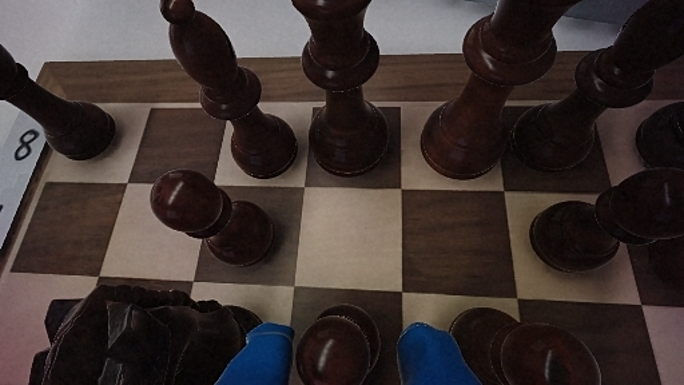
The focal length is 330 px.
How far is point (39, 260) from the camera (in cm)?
13.4
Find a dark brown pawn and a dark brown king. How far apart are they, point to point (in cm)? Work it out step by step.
Dark brown pawn: at (191, 209), depth ~ 8.2 cm
Dark brown king: at (516, 31), depth ~ 7.4 cm
Offset across the image ~ 8.8 cm
Depth offset = 8.2 - 7.4 = 0.8 cm
Distance = sqrt(offset across the image**2 + depth offset**2) = sqrt(8.8**2 + 0.8**2) = 8.8 cm
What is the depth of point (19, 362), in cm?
12.0
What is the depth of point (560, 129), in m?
0.11
